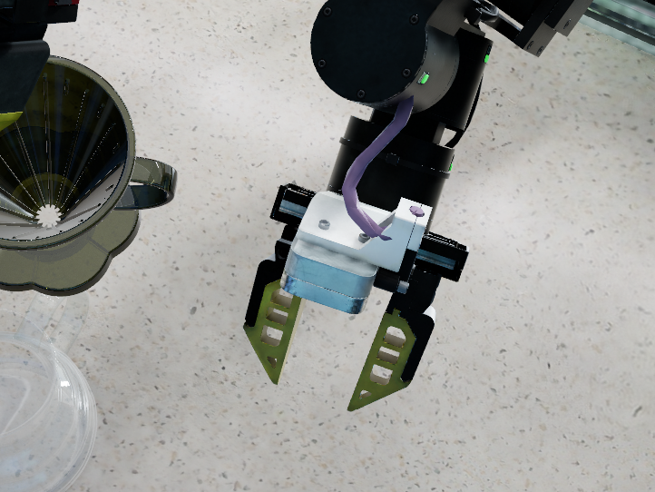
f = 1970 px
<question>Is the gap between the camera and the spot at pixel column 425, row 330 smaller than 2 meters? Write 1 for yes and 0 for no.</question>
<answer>1</answer>
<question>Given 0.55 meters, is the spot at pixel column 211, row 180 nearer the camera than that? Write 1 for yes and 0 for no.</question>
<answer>0</answer>
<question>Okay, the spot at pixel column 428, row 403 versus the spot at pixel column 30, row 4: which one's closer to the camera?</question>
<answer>I'd say the spot at pixel column 30, row 4.</answer>
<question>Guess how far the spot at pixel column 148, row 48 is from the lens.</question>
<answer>Around 1.254 meters.</answer>
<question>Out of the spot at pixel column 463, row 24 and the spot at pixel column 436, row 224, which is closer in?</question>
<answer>Closer: the spot at pixel column 463, row 24</answer>
